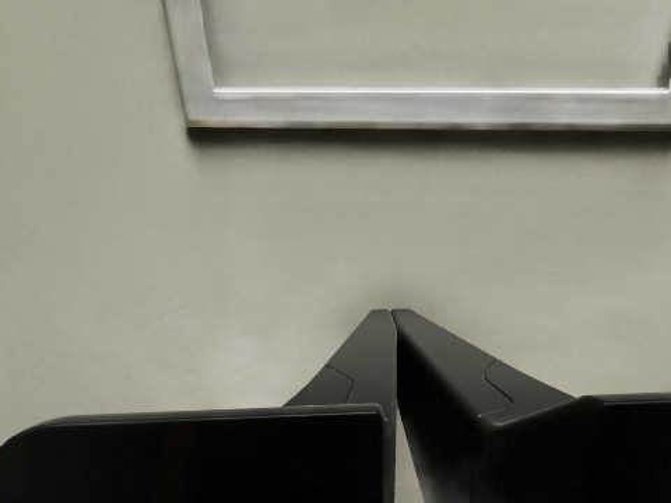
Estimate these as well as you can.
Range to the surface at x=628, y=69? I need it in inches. From where the picture was taken, the surface at x=628, y=69 is about 3.1 in away.
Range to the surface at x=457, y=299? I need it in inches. From where the picture was taken, the surface at x=457, y=299 is about 4.1 in away.
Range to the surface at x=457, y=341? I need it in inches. From where the picture was taken, the surface at x=457, y=341 is about 3.2 in away.
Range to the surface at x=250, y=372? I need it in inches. From where the picture was taken, the surface at x=250, y=372 is about 4.9 in away.
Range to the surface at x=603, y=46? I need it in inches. From where the picture was taken, the surface at x=603, y=46 is about 3.0 in away.
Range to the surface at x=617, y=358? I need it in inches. From where the picture was taken, the surface at x=617, y=358 is about 4.3 in away.
